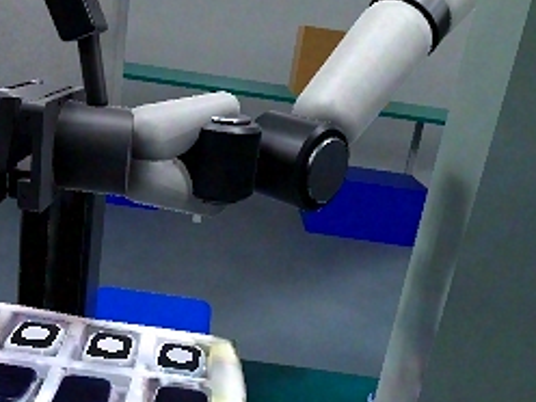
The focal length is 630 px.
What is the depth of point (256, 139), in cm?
41.6
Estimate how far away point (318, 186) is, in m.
0.434
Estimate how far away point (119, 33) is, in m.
0.708
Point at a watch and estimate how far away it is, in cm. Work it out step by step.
Location: (20, 340)
Edge pixels: (10, 334), (60, 341)
Size in pixels = √((60 − 10)² + (341 − 334)²) = 50 px
Physical size ≈ 3.6 cm
Distance = focal length × physical size / size in pixels = 630 × 3.6 / 50 = 45.4 cm
